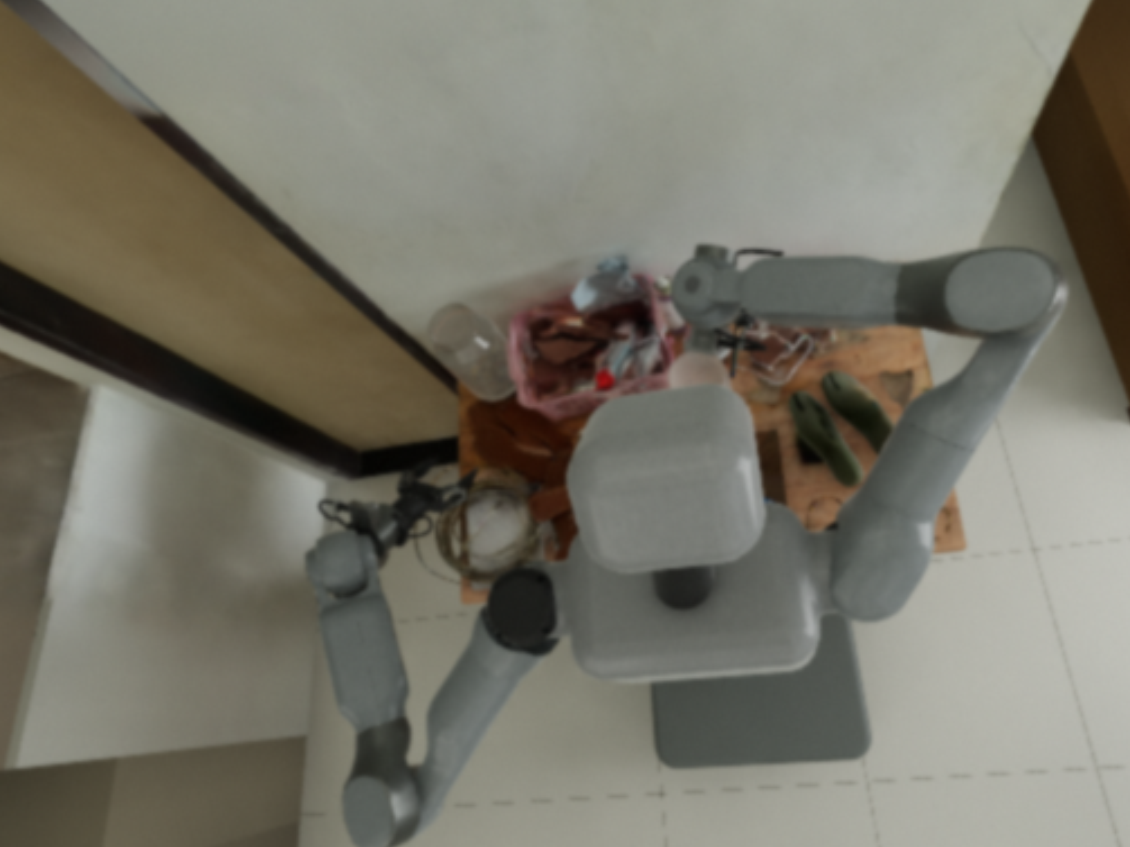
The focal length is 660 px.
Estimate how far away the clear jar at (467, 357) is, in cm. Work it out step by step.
Real size: about 14.7 cm
Endpoints: (451, 374), (498, 328)
Apparent size = sqrt((498 - 451)^2 + (374 - 328)^2) = 66 px
Depth = focal length * real size / apparent size = 660 * 14.7 / 66 = 147.0 cm
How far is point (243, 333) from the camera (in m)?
1.75
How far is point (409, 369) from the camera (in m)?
2.01
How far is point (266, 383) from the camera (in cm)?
202.0
